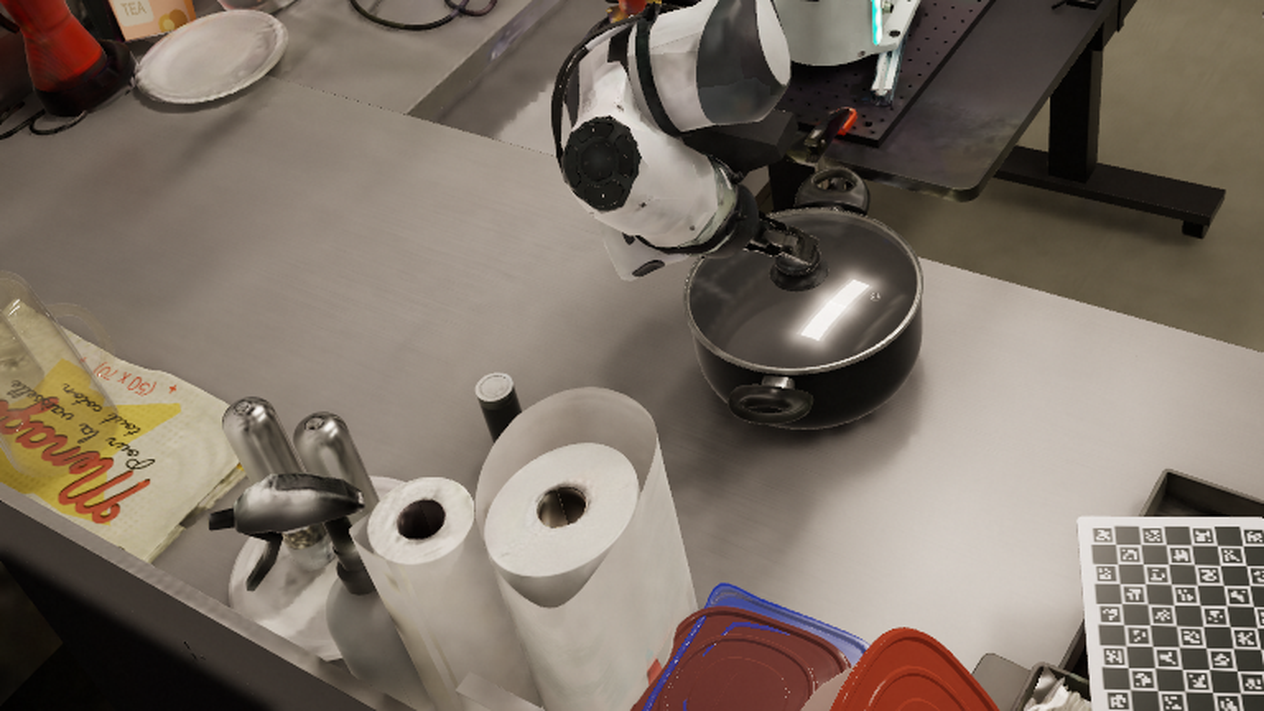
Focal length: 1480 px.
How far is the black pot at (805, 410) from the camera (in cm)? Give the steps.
Real size ~ 21.2 cm
Edges: (712, 388), (917, 358)
Size in the image = sqrt((917 - 712)**2 + (388 - 358)**2) = 207 px
Depth = focal length * real size / size in the image = 1480 * 21.2 / 207 = 151.6 cm
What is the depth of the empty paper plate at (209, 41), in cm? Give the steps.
Real size ~ 23.8 cm
Edges: (136, 82), (287, 31)
Size in the image = sqrt((287 - 136)**2 + (82 - 31)**2) = 159 px
Depth = focal length * real size / size in the image = 1480 * 23.8 / 159 = 221.5 cm
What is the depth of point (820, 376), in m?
1.445
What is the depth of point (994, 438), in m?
1.480
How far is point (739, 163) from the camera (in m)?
1.282
